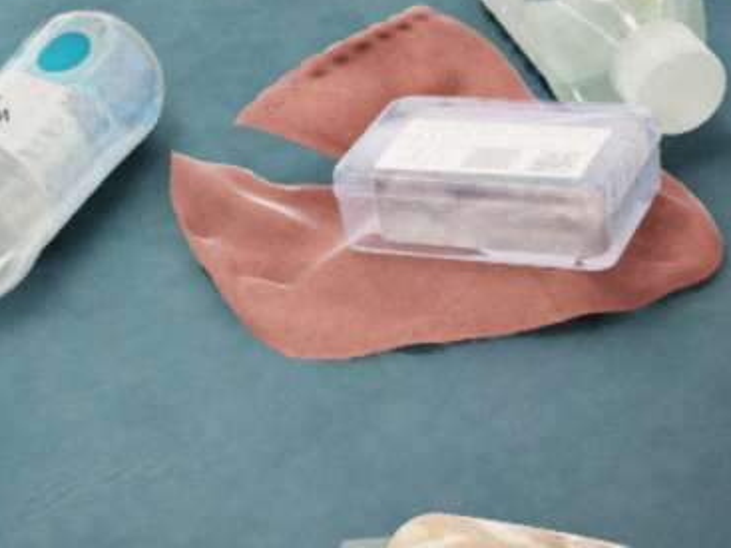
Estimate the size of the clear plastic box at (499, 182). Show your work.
Actual size: about 10.1 cm
Opposite edges: (332, 176), (658, 188)
Size in pixels = sqrt((658 - 332)^2 + (188 - 176)^2) = 326 px
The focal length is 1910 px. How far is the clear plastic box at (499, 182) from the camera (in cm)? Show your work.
Depth = focal length * actual size / size in pixels = 1910 * 10.1 / 326 = 59.2 cm
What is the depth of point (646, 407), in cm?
54.8
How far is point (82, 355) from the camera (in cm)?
62.9
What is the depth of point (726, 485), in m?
0.517
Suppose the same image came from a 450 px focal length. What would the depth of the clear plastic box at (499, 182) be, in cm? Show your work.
Depth = focal length * actual size / size in pixels = 450 * 10.1 / 326 = 13.9 cm
